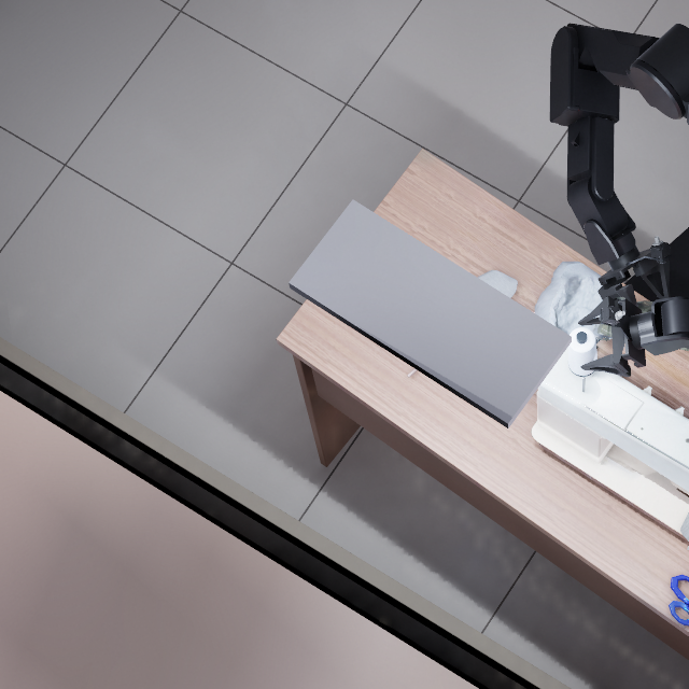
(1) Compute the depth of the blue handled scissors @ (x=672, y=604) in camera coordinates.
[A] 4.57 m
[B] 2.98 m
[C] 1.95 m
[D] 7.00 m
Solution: A
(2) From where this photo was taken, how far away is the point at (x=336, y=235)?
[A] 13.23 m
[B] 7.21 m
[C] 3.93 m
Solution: C
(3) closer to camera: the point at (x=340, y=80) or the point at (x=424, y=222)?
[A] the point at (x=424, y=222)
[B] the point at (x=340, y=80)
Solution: A
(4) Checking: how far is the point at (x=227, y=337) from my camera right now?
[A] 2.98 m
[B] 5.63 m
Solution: B
